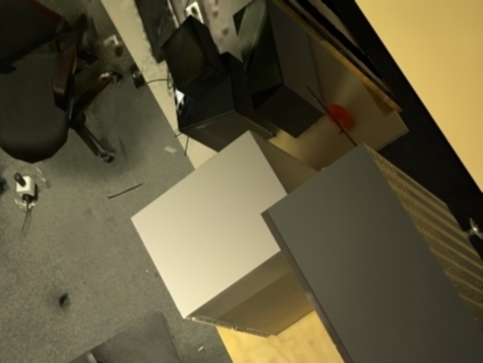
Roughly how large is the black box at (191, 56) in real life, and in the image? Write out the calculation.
Real size ≈ 25.1 cm
Endpoints: (179, 26), (206, 92)
Size in the image = √((206 - 179)² + (92 - 26)²) = 71 px
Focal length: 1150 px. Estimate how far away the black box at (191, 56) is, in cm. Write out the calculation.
Depth = focal length × real size / size in the image = 1150 × 25.1 / 71 = 406.5 cm
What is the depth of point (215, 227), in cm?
346.1
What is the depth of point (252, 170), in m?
3.436
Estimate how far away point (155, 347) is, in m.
5.261
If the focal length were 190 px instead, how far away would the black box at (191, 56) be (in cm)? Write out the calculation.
Depth = focal length × real size / size in the image = 190 × 25.1 / 71 = 67.2 cm
